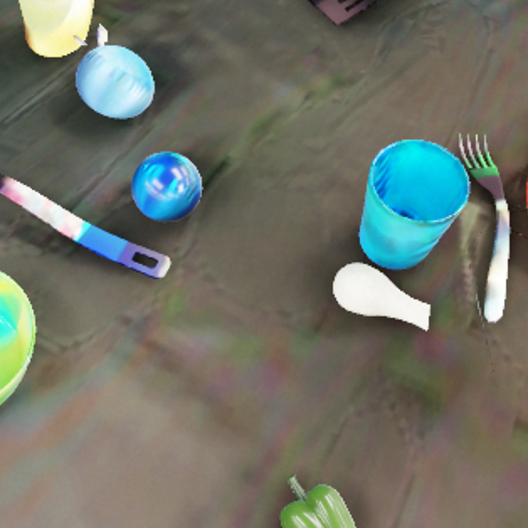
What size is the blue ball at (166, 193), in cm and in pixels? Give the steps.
Physical size ~ 5.6 cm
Edge pixels: (166, 151), (166, 221)
Size in the image = 221 - 151 = 70 px
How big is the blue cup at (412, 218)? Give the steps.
Physical size ~ 10.3 cm
Edge pixels: (405, 268), (425, 141)
Size in the image = sqrt((425 - 405)**2 + (268 - 141)**2) = 129 px
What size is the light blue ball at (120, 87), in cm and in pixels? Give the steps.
Physical size ~ 6.7 cm
Edge pixels: (85, 57), (146, 108)
Size in the image = sqrt((146 - 85)**2 + (108 - 57)**2) = 80 px
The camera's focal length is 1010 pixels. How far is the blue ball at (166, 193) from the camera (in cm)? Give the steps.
Distance from the camera = focal length * physical size / size in the image = 1010 * 5.6 / 70 = 80.8 cm
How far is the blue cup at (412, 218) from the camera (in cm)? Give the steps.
Distance from the camera = focal length * physical size / size in the image = 1010 * 10.3 / 129 = 80.6 cm
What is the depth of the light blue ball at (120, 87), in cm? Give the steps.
Distance from the camera = focal length * physical size / size in the image = 1010 * 6.7 / 80 = 84.6 cm
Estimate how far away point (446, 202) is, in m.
0.791
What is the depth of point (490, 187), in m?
0.850
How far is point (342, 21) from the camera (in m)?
0.948
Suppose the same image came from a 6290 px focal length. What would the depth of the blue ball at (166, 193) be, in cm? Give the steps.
Distance from the camera = focal length * physical size / size in the image = 6290 * 5.6 / 70 = 503.2 cm
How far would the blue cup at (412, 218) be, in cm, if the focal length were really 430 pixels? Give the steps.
Distance from the camera = focal length * physical size / size in the image = 430 * 10.3 / 129 = 34.3 cm
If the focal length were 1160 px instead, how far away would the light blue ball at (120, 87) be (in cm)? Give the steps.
Distance from the camera = focal length * physical size / size in the image = 1160 * 6.7 / 80 = 97.2 cm
